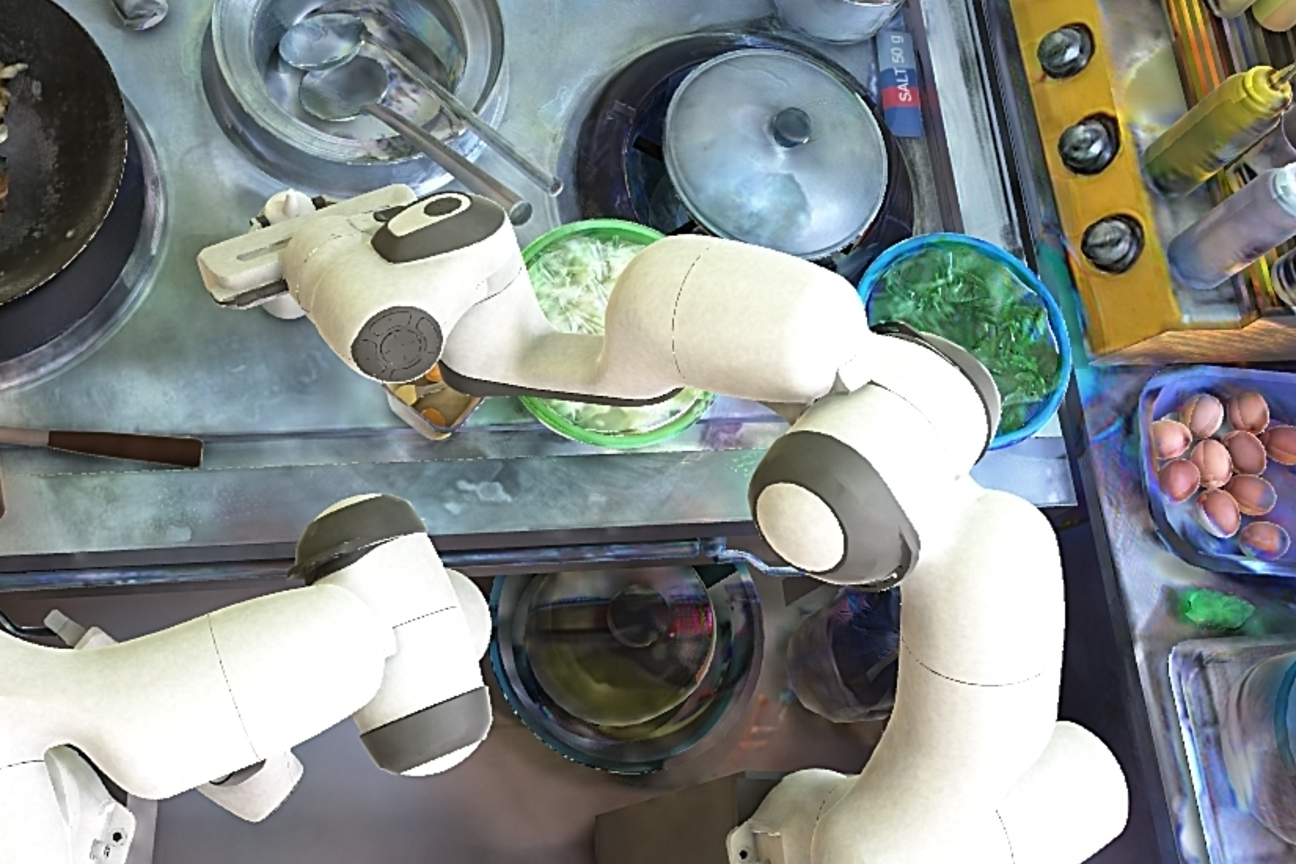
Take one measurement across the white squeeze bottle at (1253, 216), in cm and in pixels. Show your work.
Actual size ≈ 6.4 cm
Edges: (1237, 191), (1274, 247)
Apparent size = sqrt((1274 - 1237)^2 + (247 - 191)^2) = 67 px
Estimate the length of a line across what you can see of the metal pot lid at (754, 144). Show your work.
Actual size ≈ 25.0 cm
Edges: (663, 121), (887, 179)
Apparent size = sqrt((887 - 663)^2 + (179 - 121)^2) = 231 px
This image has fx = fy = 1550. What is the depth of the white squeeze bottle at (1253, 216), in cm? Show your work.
Depth = focal length * actual size / apparent size = 1550 * 6.4 / 67 = 148.1 cm
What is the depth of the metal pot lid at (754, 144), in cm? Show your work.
Depth = focal length * actual size / apparent size = 1550 * 25.0 / 231 = 167.7 cm
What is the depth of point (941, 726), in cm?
107.5
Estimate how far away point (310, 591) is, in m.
1.103
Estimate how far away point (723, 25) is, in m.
1.811
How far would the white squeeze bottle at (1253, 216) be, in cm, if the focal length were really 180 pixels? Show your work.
Depth = focal length * actual size / apparent size = 180 * 6.4 / 67 = 17.2 cm
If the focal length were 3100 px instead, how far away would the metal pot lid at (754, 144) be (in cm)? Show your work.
Depth = focal length * actual size / apparent size = 3100 * 25.0 / 231 = 335.5 cm
